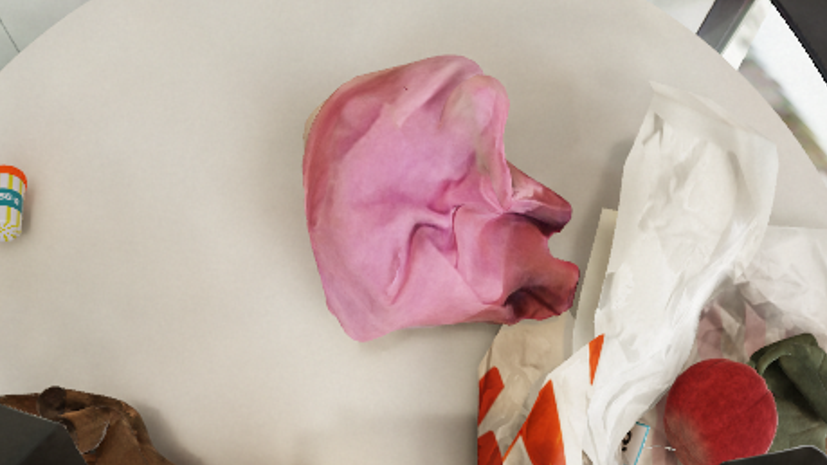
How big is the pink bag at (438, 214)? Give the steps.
True span ≈ 14.5 cm
Edges: (413, 61), (456, 322)
Apparent span = sqrt((456 - 413)^2 + (322 - 61)^2) = 265 px
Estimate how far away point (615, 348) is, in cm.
22.0
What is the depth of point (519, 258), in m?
0.266
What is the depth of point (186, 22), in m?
0.408
